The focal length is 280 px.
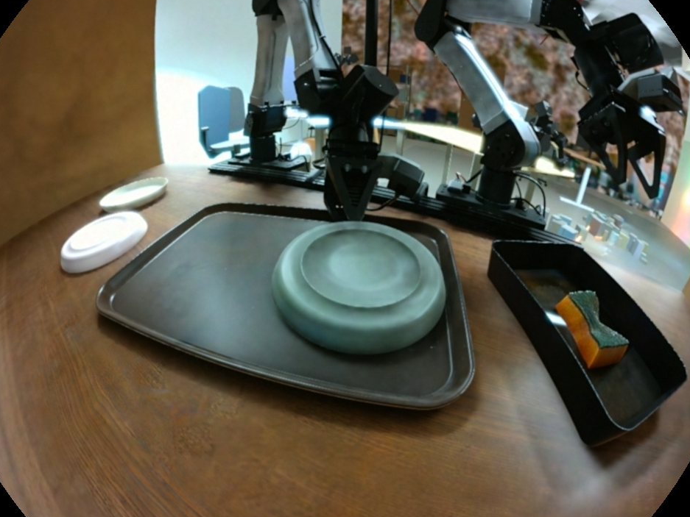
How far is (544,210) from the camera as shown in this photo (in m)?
0.405

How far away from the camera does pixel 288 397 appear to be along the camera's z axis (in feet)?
0.613

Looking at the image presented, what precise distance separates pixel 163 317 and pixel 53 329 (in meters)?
0.172

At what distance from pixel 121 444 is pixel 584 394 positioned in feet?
1.159

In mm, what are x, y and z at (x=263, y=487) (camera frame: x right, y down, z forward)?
(-49, 142, 127)

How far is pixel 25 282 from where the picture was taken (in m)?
0.248

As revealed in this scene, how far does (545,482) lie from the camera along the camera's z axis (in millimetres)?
115

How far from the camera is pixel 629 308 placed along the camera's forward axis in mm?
218

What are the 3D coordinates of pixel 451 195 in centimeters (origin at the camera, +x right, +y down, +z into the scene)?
(17.8, -10.4, 43.5)

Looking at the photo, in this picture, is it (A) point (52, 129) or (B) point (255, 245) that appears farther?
(A) point (52, 129)

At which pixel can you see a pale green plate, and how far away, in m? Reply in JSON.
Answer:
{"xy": [390, 301], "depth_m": 0.241}

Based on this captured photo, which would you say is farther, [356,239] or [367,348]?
[356,239]

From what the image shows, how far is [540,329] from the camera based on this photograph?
21.1cm

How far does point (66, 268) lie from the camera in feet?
0.929

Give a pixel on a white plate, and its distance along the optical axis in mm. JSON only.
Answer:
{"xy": [93, 244], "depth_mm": 314}

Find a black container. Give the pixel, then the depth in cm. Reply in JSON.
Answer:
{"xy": [548, 266], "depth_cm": 33.5}

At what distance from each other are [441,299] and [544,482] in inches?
7.48

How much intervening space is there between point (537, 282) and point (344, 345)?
0.273 metres

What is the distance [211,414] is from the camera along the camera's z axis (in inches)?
6.53

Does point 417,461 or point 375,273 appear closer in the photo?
point 417,461
